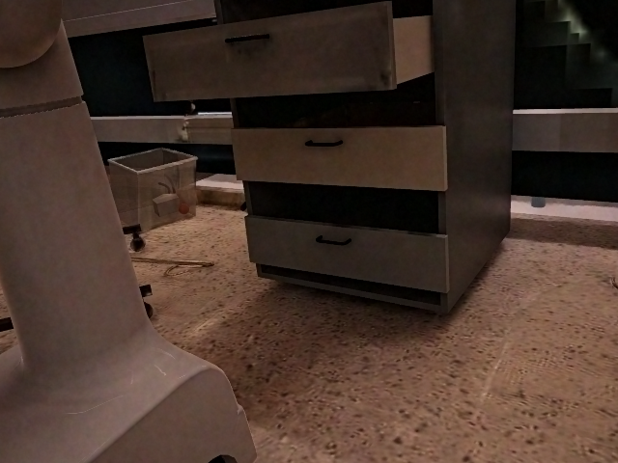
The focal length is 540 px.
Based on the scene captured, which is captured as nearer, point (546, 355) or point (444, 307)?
point (546, 355)

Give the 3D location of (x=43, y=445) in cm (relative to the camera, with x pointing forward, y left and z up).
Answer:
(65.7, 32.0, -25.9)

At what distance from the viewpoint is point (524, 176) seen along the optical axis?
1763mm

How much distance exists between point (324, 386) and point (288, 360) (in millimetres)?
141

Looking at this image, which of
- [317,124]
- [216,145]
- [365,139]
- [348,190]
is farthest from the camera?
[216,145]

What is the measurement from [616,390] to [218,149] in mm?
1868

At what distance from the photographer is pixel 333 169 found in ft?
4.271

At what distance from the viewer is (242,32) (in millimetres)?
1029

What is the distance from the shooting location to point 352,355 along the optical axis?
1258 mm

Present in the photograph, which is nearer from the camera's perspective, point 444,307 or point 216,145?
point 444,307

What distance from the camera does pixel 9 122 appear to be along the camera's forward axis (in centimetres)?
63.3

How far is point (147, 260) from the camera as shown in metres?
1.967

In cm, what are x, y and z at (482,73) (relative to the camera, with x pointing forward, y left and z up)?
(131.0, -42.7, 38.9)

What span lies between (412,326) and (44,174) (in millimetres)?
952

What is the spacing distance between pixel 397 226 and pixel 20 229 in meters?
1.177

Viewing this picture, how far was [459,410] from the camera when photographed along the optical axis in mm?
1041

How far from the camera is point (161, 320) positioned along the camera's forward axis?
5.004ft
